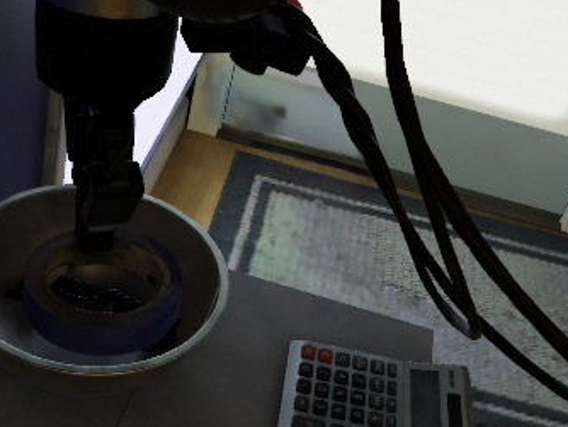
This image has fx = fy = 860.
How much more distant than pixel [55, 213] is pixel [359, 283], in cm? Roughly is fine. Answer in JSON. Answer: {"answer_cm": 127}
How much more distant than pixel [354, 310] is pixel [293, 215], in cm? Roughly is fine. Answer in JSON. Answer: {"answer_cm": 135}
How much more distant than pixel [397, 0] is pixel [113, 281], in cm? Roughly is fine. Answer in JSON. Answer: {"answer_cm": 43}
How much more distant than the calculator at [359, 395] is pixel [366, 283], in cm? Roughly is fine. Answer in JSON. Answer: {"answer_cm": 131}
